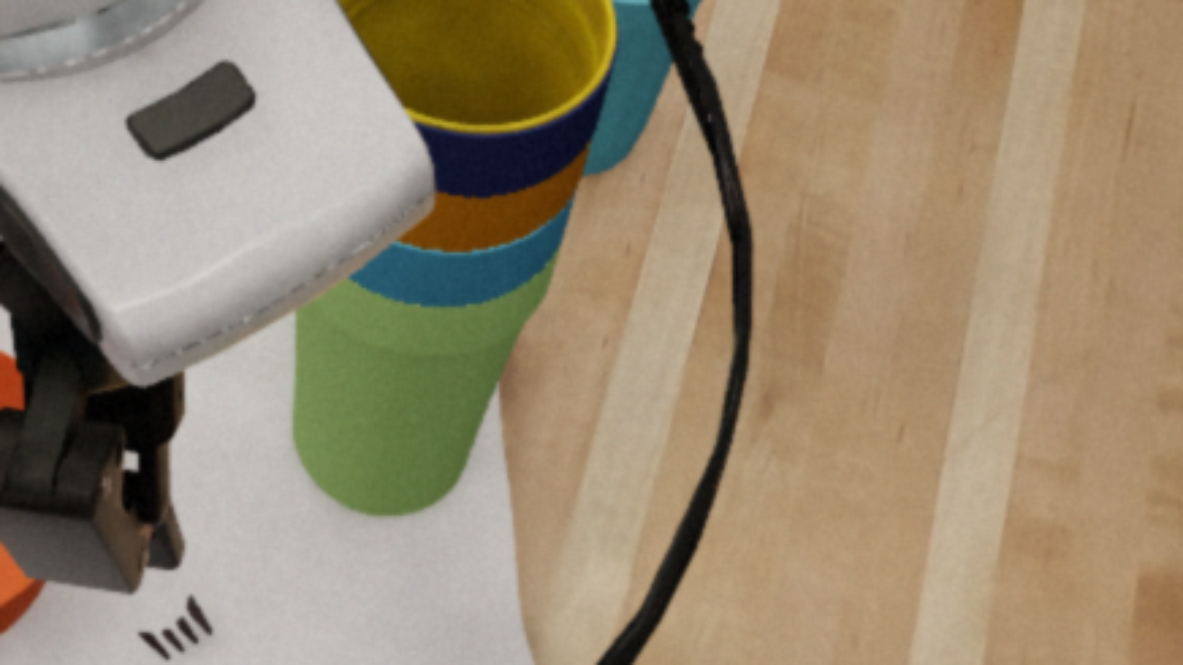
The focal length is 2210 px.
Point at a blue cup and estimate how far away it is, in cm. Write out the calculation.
Position in the image: (454, 289)
Endpoints: (371, 290), (564, 238)
Size in the image = √((564 - 371)² + (290 - 238)²) = 200 px
True size ≈ 6.3 cm
Depth = focal length × true size / size in the image = 2210 × 6.3 / 200 = 69.6 cm
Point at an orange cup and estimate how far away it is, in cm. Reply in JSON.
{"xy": [454, 229], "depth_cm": 64.7}
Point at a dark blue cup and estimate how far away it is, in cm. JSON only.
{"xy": [492, 172], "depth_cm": 62.6}
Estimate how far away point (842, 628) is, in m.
0.81
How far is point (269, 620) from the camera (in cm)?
78.3
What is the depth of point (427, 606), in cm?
79.5
